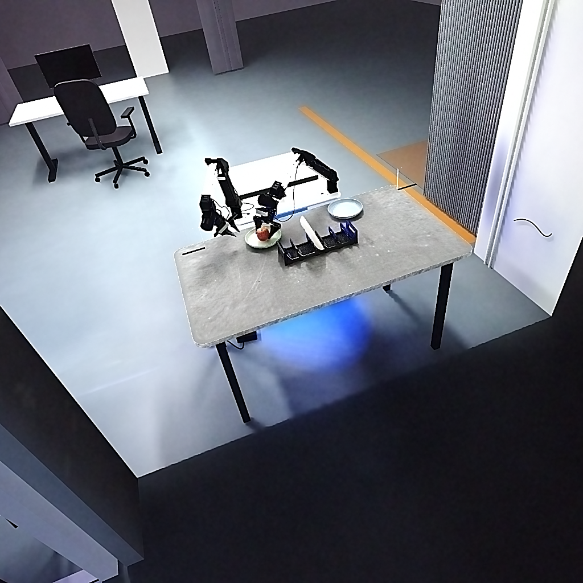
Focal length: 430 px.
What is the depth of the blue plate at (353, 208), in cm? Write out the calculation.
Real span ≈ 19.2 cm
Opposite edges: (327, 208), (361, 208)
Span in pixels = 361 − 327 = 34 px
Distance = focal length × real span / span in pixels = 430 × 19.2 / 34 = 242.8 cm
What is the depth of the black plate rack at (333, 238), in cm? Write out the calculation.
Real span ≈ 41.5 cm
Opposite edges: (278, 254), (357, 230)
Span in pixels = √((357 − 278)² + (254 − 230)²) = 83 px
Distance = focal length × real span / span in pixels = 430 × 41.5 / 83 = 215.0 cm
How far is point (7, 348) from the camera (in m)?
1.340
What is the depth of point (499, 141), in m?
2.602
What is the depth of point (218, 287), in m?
2.074
